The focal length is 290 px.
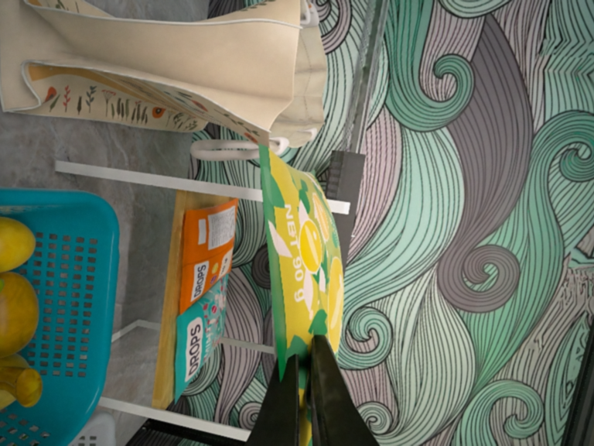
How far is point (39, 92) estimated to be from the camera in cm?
28.5

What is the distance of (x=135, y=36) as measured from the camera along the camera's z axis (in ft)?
0.852

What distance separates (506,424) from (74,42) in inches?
40.03

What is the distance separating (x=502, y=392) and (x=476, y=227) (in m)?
0.380

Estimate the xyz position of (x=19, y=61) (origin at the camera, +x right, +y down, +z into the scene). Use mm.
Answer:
(-278, -162, 289)

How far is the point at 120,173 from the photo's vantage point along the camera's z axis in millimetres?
336

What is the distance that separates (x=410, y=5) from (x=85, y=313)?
0.841m

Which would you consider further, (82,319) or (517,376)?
(517,376)

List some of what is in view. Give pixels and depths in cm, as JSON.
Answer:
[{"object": "yellow lemon", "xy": [7, 236], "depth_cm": 26.2}, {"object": "cream grocery bag", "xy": [50, 51], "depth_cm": 31.1}, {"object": "teal candy bag", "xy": [206, 319], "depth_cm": 41.0}, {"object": "orange candy bag", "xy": [199, 234], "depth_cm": 35.7}, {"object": "teal basket", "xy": [77, 216], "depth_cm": 30.4}]

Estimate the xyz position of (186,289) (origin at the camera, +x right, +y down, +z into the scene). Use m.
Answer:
(-0.138, 0.082, 0.359)

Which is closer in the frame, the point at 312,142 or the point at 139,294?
the point at 139,294

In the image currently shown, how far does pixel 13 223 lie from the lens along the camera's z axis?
0.273m

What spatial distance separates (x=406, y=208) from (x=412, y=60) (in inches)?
12.64

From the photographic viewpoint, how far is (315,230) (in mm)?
101

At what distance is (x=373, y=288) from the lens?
26.47 inches

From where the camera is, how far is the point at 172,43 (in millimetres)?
263

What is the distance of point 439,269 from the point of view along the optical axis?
2.131 feet

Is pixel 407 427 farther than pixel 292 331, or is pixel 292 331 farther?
pixel 407 427
